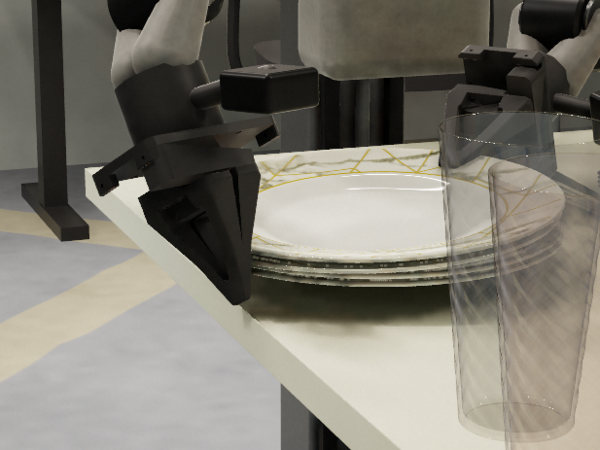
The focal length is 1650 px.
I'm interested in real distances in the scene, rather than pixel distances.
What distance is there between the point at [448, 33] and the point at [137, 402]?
1.54 meters
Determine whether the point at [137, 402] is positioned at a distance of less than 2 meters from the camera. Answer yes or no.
No
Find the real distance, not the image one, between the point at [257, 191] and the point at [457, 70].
0.60 meters
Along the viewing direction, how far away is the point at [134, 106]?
0.98 meters
